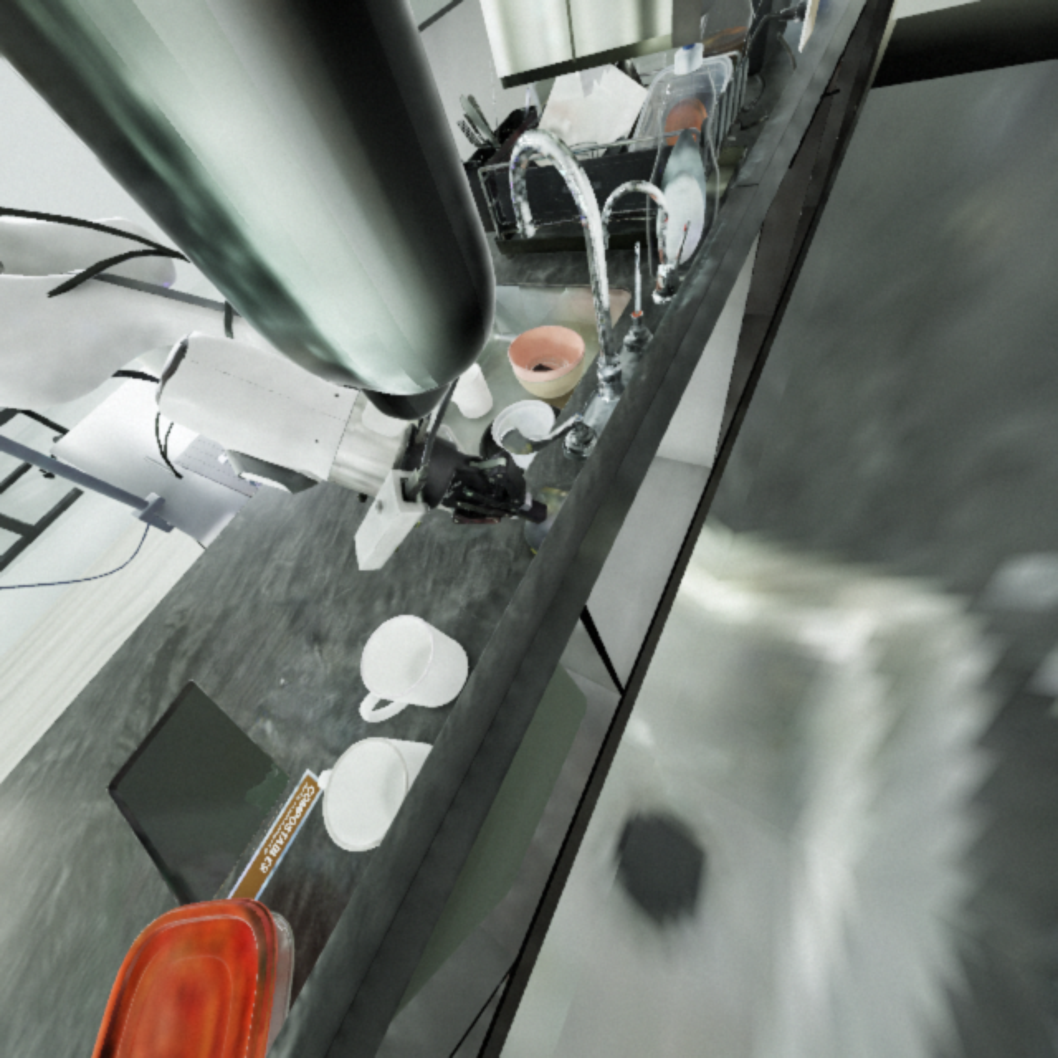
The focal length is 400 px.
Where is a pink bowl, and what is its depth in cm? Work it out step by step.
Position in the image: (523, 346)
Edge pixels: (510, 364), (583, 340)
Apparent size = sqrt((583 - 510)**2 + (364 - 340)**2) = 77 px
Real size ~ 15.4 cm
Distance = focal length * real size / apparent size = 400 * 15.4 / 77 = 80.0 cm
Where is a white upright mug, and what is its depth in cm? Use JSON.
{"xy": [415, 670], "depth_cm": 45.5}
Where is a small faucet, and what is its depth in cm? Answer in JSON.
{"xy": [668, 285], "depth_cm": 64.1}
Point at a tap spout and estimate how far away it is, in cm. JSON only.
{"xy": [538, 146], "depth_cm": 37.8}
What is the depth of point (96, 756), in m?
0.525
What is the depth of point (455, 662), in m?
0.411
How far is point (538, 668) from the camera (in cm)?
37.1
